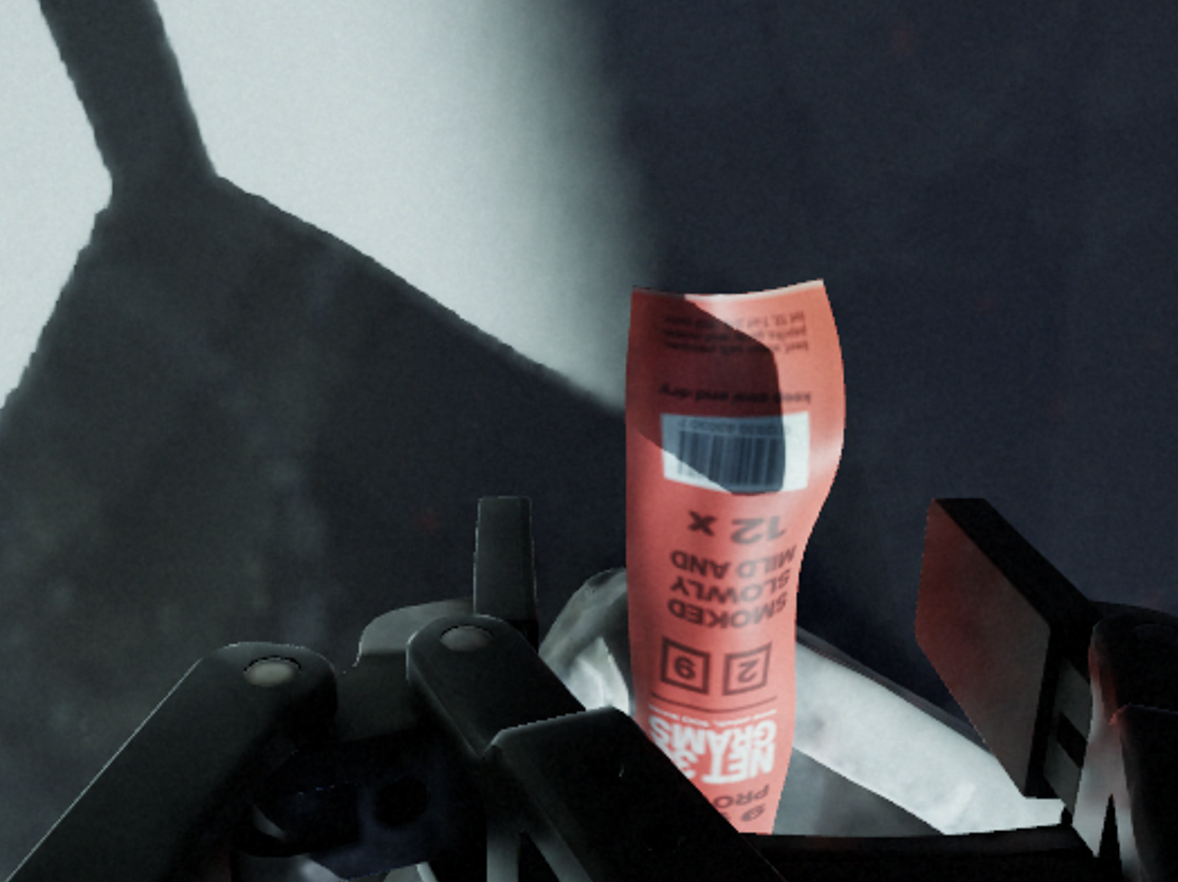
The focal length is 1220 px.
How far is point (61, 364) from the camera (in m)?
0.296
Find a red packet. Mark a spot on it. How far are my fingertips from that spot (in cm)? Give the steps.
Where the fingertips would meet: pixel (718, 556), depth ≈ 16.9 cm
Red packet: pixel (723, 382), depth ≈ 17.7 cm
Ahead = object depth - fingertip depth = 17.7 - 16.9 = 0.8 cm
Right of the fingertips ≈ 0.2 cm
Down from the fingertips ≈ -2.5 cm
Straight-line distance = sqrt(ahead^2 + right^2 + down^2) = sqrt(0.8^2 + 0.2^2 + (-2.5)^2) = 2.6 cm
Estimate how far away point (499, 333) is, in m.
0.292
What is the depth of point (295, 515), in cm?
30.0
